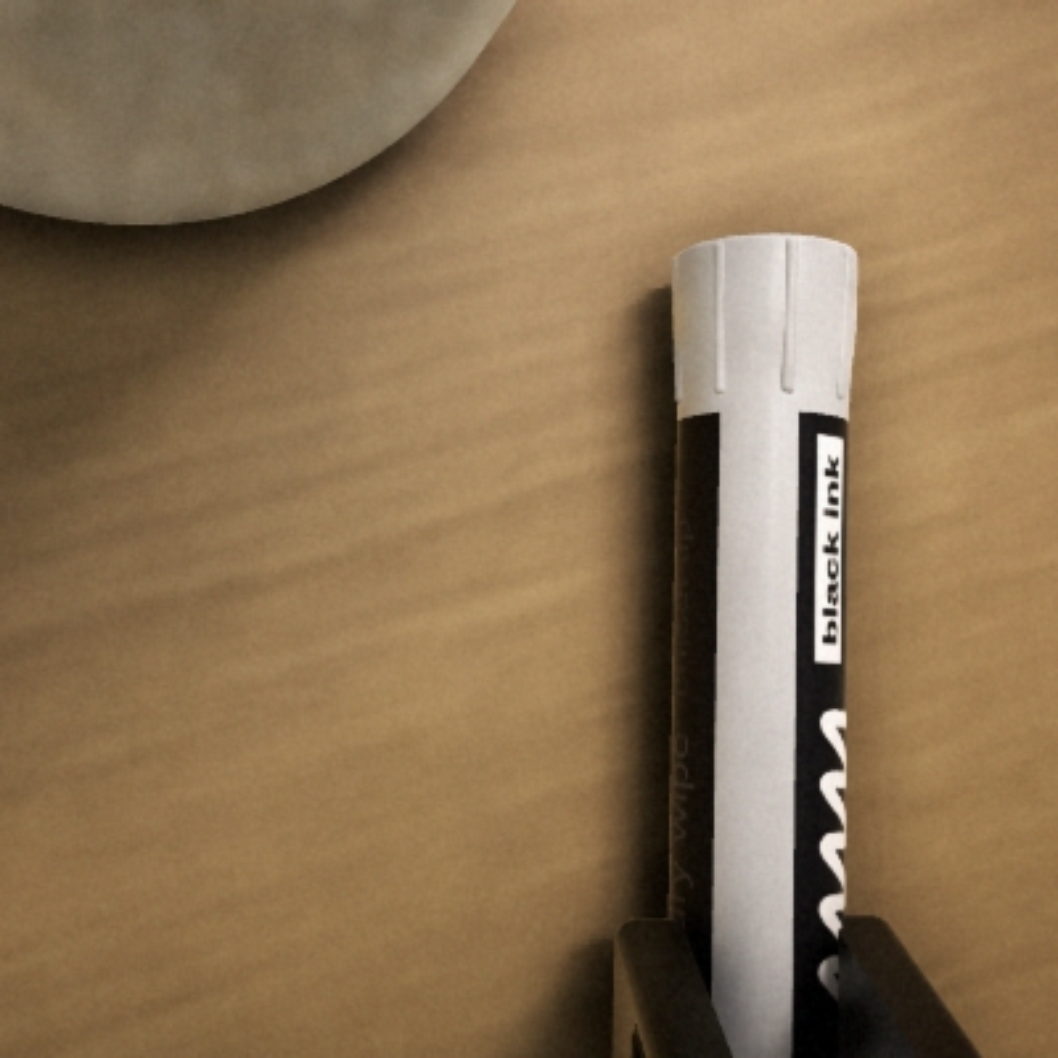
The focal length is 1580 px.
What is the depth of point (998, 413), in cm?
18.3
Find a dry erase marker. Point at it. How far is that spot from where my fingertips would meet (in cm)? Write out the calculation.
Where the fingertips would meet: pixel (745, 1007), depth ≈ 16.4 cm
Dry erase marker: pixel (755, 728), depth ≈ 15.5 cm
Ahead = object depth − fingertip depth = 15.5 − 16.4 = -0.9 cm
Right of the fingertips ≈ -0.1 cm
Down from the fingertips ≈ -3.0 cm
Distance = √(ahead² + right² + down²) = √((-0.9)² + (-0.1)² + (-3.0)²) = 3.1 cm
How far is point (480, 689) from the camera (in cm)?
16.7
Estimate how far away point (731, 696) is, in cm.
15.6
